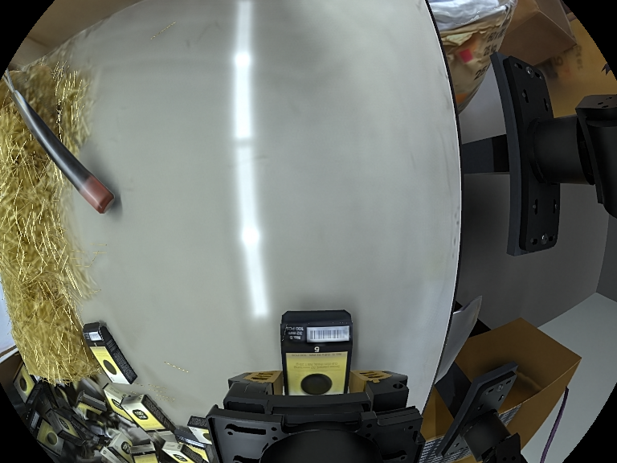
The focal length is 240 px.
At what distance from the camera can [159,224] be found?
18.0 cm

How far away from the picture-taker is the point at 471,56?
0.28 m

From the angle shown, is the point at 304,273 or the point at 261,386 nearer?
the point at 261,386

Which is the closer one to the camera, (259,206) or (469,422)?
(259,206)

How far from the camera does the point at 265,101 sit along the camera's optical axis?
16.4 centimetres

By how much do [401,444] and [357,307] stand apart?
12.4 cm

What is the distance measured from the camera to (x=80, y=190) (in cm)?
14.1

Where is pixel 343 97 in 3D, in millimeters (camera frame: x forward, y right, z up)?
(164, 27, 105)

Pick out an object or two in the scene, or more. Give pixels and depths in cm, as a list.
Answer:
- small box (326, 337): 15.1 cm
- dark curved rod (54, 146): 11.7 cm

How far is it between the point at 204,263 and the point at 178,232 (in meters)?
0.04

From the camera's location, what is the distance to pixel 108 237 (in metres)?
0.18

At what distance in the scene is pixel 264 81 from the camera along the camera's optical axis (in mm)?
161

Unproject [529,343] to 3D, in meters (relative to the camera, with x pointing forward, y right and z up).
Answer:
(0.424, 0.652, -0.331)

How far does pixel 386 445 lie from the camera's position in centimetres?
7.5

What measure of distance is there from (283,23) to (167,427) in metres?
0.51

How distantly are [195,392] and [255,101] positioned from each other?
0.31 metres

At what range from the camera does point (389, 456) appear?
7.2 cm

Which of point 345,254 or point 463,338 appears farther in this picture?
point 463,338
